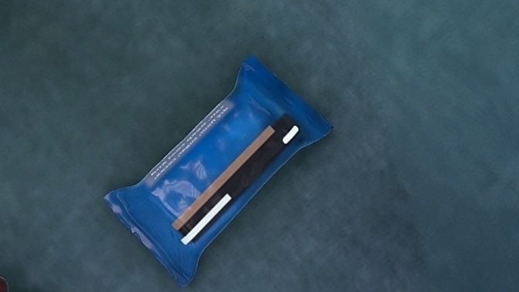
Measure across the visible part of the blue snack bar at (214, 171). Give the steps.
Real size: about 12.0 cm
Opposite edges: (143, 242), (294, 92)
Size in pixels = sqrt((294 - 143)^2 + (242 - 92)^2) = 213 px
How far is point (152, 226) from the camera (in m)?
0.213
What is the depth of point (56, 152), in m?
0.237
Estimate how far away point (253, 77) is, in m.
0.232
